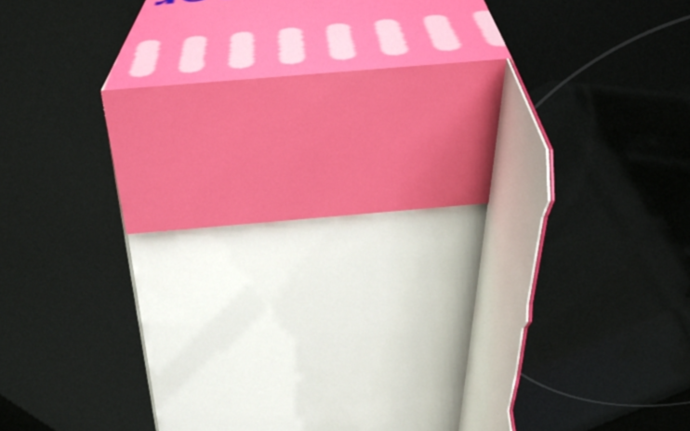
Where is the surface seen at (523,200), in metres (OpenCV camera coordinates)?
(0.024, -0.002, 0.108)

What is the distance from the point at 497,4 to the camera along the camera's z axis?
26.9 centimetres

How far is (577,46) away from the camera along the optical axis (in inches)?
10.98

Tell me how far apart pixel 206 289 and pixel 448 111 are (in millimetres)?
54

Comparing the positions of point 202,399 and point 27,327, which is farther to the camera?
point 27,327

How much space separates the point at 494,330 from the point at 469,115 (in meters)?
0.035

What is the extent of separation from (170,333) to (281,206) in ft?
0.123

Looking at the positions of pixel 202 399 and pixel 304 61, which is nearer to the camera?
pixel 304 61

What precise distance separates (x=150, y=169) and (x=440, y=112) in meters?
0.046

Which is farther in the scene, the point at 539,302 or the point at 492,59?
the point at 539,302

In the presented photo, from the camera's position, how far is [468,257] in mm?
138

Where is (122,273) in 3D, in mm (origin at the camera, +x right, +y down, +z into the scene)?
(-94, 25, 331)

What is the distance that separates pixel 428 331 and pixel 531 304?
44 mm

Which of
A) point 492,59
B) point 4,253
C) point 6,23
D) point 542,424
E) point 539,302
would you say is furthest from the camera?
point 542,424

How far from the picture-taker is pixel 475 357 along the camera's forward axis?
0.143 meters

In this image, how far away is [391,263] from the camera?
0.138 m

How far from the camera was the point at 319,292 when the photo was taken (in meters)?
0.142

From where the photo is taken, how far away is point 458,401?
0.159 metres

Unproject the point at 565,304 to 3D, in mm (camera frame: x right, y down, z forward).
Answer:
(97, 39, 348)

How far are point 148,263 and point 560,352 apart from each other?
0.270 m

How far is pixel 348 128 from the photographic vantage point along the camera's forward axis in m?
0.121

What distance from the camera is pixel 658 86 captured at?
0.948ft

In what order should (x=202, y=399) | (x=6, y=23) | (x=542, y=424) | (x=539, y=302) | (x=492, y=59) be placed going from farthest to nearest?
(x=542, y=424) → (x=539, y=302) → (x=6, y=23) → (x=202, y=399) → (x=492, y=59)
